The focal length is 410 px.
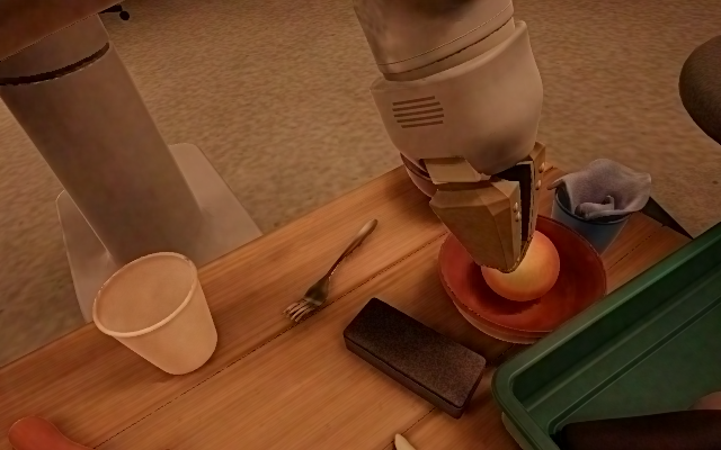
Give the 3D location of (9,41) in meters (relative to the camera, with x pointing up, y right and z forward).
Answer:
(0.077, -0.146, 0.172)

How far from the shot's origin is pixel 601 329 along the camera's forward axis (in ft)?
1.132

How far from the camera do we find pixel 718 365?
359 millimetres

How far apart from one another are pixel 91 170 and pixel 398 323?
49.6 centimetres

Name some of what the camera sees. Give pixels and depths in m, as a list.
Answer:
- silver fork (321, 291): 0.455 m
- black eraser (410, 358): 0.364 m
- white cup (141, 320): 0.404 m

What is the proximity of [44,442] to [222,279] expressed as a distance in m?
0.210

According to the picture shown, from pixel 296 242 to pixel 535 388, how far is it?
308 millimetres

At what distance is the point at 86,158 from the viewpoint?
1.902 feet

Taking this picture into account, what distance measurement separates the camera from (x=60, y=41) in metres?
0.496

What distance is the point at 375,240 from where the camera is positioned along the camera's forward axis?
1.672 feet

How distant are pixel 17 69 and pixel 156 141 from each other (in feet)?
0.627

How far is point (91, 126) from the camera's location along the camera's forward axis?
559mm

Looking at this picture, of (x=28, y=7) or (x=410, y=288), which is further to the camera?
(x=410, y=288)

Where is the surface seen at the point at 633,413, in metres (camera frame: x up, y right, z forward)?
(-0.154, 0.223, 0.338)

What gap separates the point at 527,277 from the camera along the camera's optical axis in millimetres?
379

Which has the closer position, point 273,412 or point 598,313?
point 598,313

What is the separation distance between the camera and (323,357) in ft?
1.325
